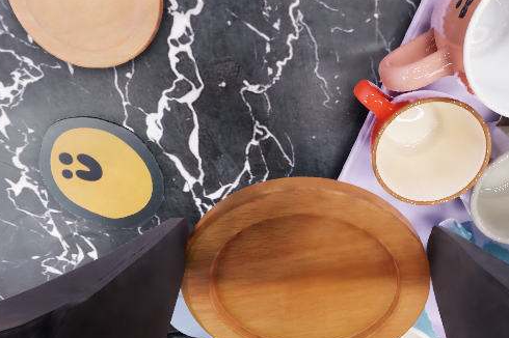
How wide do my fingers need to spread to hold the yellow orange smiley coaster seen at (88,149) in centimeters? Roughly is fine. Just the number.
9
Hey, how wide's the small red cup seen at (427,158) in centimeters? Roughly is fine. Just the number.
7
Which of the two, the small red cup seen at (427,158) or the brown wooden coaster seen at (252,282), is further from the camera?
small red cup
